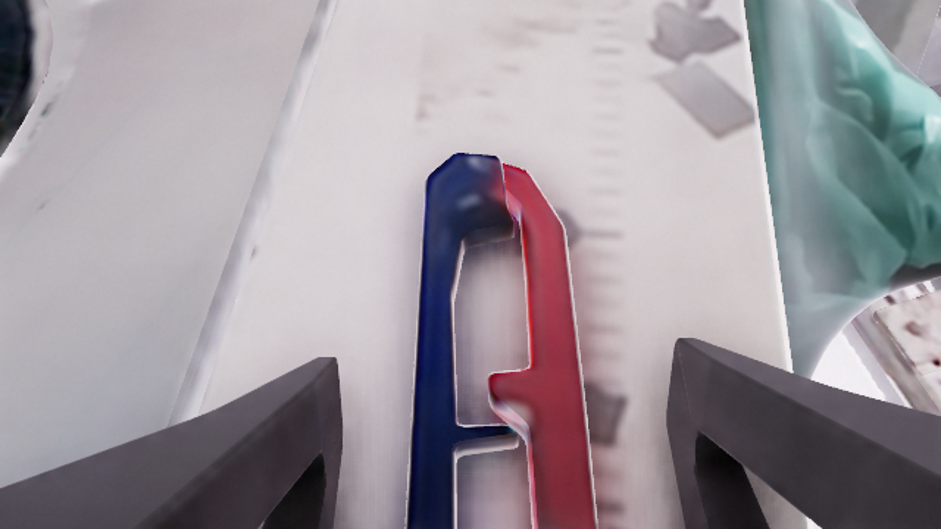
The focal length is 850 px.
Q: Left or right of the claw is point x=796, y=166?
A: Right, I think.
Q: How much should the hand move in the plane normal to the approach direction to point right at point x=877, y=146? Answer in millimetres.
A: The in-plane displacement from the gripper axis to point x=877, y=146 amounts to 157 millimetres to the right and 34 millimetres down.
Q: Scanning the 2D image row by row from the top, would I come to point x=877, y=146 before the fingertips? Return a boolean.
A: True.
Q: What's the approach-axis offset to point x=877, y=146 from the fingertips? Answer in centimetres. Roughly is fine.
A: That'd be 23 centimetres.
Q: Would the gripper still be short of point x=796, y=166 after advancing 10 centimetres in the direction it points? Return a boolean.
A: true
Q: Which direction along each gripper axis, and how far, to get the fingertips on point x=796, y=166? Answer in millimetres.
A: Move 103 millimetres to the right, 23 millimetres down and 166 millimetres forward.
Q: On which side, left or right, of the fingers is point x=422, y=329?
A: Pretty sure it's left.
